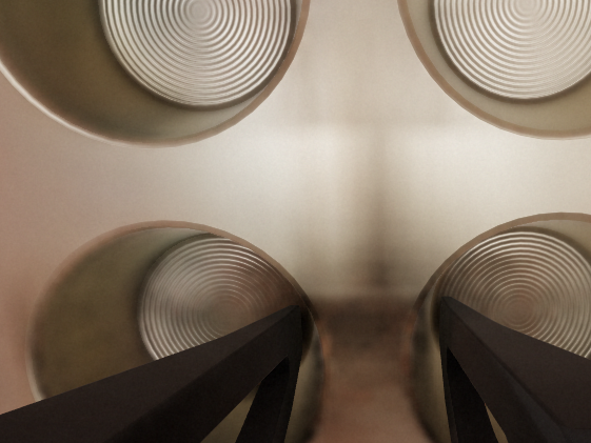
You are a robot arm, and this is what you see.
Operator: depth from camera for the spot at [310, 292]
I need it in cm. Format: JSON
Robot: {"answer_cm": 9.2}
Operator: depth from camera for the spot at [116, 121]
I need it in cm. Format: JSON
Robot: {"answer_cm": 10.2}
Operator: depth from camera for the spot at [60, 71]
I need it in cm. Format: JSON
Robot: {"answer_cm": 10.5}
